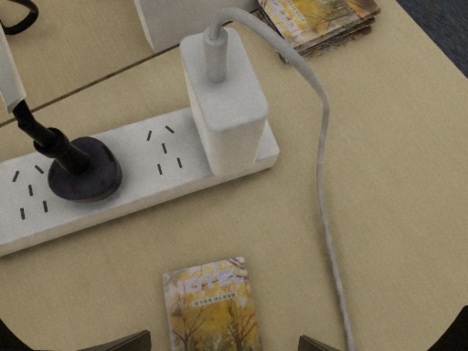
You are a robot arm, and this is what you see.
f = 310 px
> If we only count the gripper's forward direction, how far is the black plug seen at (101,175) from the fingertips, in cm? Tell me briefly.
4.5 cm along the approach axis.
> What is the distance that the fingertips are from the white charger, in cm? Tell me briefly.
About 11.8 cm straight-line.
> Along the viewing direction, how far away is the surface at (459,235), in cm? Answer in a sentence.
Its depth is about 21.2 cm.
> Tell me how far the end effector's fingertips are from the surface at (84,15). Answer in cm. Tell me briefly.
My estimate: 26.6 cm.
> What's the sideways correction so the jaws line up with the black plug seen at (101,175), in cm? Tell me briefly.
Looks like 6.7 cm to the left.
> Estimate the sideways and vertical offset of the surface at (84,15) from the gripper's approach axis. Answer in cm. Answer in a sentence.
The sideways and vertical offset from the gripper's axis to the surface at (84,15) is 12.1 cm to the left and 15.7 cm up.
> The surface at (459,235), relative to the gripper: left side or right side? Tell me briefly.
My answer: right.
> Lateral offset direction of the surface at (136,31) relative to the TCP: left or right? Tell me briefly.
Going by the photo, left.
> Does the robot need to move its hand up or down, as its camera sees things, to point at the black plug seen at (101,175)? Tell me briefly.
Should be up.
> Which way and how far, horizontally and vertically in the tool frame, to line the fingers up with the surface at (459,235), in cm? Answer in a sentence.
Go 16.0 cm to the right and 1.2 cm up.
